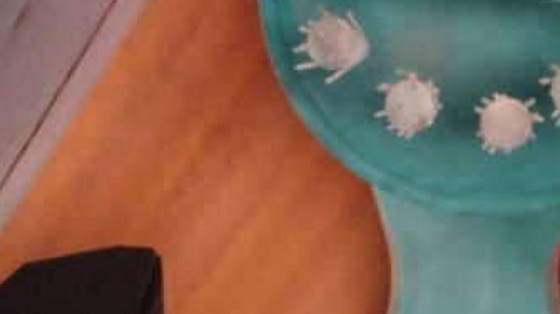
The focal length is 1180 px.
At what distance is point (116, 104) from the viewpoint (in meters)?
0.130

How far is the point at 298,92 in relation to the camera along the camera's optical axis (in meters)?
0.103

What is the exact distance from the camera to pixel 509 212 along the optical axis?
0.099 m

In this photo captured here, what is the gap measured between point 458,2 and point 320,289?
0.044 metres

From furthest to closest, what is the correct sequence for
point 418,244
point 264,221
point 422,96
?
point 264,221
point 418,244
point 422,96

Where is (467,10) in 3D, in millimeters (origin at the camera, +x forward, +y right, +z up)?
(99, 16, 12)

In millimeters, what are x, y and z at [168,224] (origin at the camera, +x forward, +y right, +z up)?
(134, -12, -8)

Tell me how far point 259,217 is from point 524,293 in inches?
1.29

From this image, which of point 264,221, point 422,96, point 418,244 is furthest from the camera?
point 264,221

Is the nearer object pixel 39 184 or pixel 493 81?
pixel 493 81

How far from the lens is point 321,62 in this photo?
0.291ft

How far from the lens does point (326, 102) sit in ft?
0.335

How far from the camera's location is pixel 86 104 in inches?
5.15

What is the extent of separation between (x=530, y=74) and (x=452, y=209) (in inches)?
0.52

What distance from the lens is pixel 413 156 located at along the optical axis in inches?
3.96

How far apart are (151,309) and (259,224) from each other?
40 millimetres

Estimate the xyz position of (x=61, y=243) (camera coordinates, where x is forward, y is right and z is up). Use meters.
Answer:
(0.139, -0.025, -0.010)

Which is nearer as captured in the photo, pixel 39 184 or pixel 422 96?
pixel 422 96

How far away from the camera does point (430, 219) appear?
10.6 cm

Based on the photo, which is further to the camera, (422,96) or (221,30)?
(221,30)

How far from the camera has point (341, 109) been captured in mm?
102

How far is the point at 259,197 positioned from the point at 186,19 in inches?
0.83
